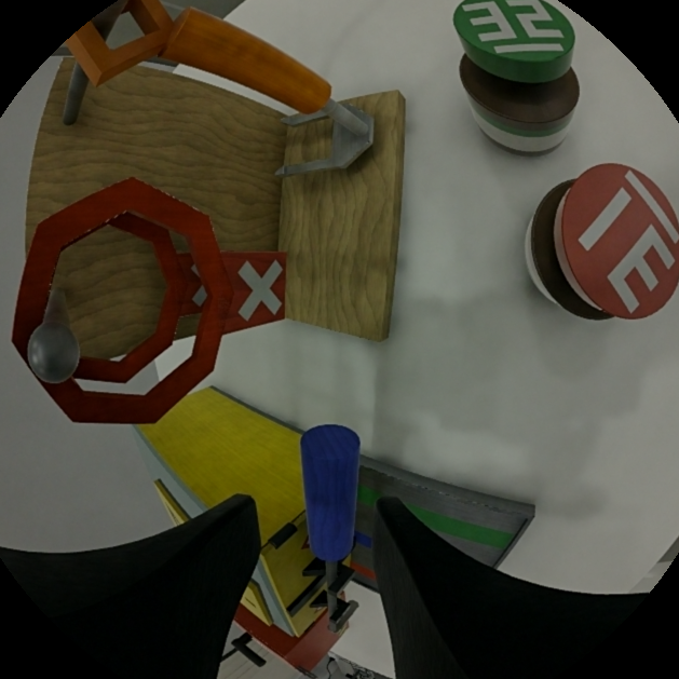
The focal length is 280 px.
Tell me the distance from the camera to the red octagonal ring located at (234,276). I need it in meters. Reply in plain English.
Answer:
0.062m.
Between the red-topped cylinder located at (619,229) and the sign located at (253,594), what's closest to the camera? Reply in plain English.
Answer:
The red-topped cylinder sits closer.
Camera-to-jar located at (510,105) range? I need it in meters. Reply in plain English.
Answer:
It's roughly 0.051m from the lens.
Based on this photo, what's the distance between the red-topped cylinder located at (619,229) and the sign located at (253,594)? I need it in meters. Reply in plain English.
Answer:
Roughly 0.201m in a straight line.
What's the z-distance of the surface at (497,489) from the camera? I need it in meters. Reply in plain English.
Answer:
0.115m.
